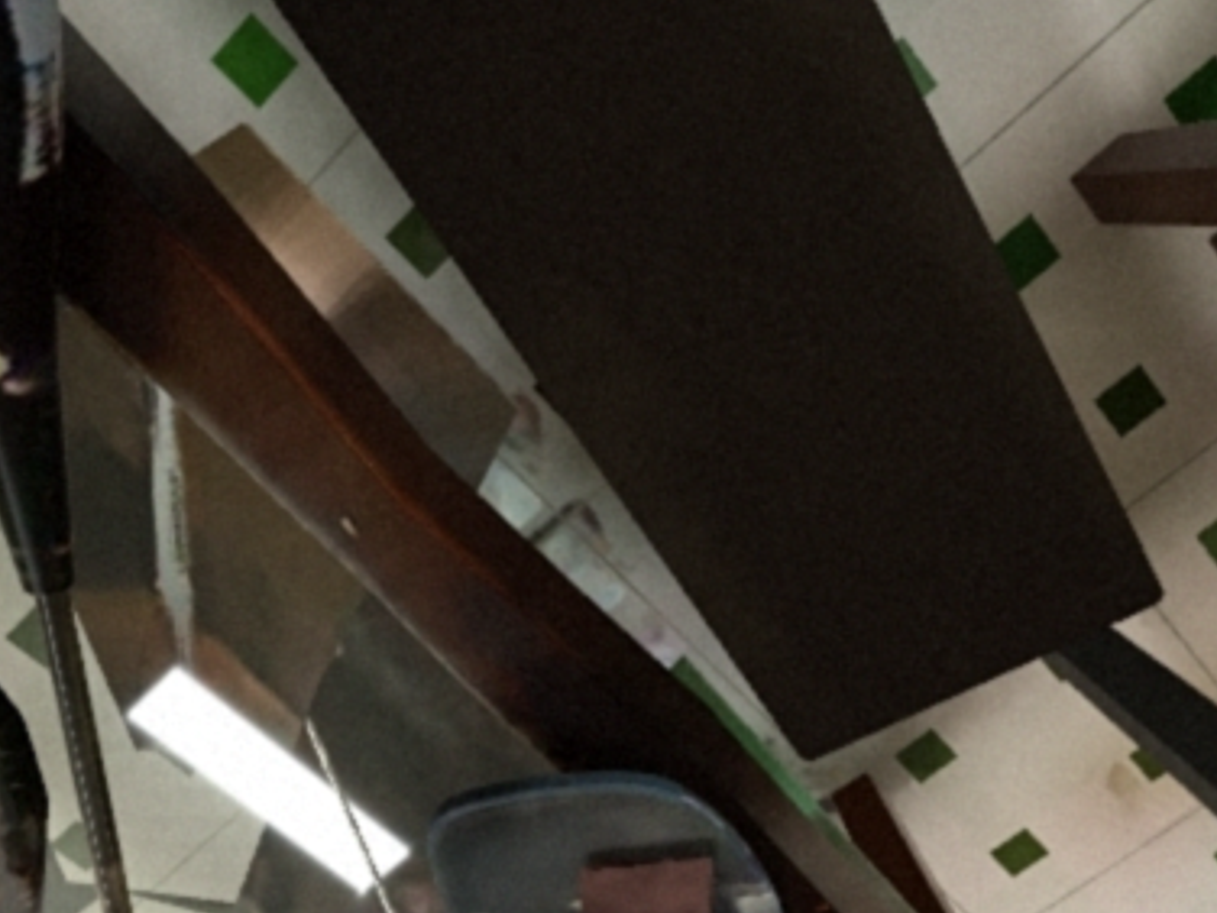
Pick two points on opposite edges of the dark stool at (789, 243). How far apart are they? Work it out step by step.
Actual span ≈ 20.1 cm
Edge pixels: (530, 370), (954, 163)
Span in the image = √((954 - 530)² + (370 - 163)²) = 472 px
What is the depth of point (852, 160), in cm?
33.7
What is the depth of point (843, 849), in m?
0.273
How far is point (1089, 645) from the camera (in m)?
0.599
